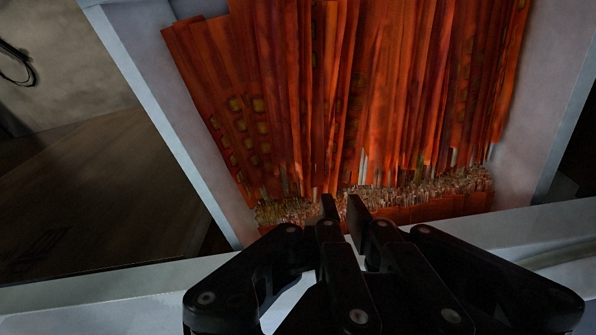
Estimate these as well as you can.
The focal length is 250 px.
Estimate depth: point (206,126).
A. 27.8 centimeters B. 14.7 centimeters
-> A
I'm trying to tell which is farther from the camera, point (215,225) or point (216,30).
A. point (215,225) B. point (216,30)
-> A
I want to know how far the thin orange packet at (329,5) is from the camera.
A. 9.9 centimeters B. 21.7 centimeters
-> B
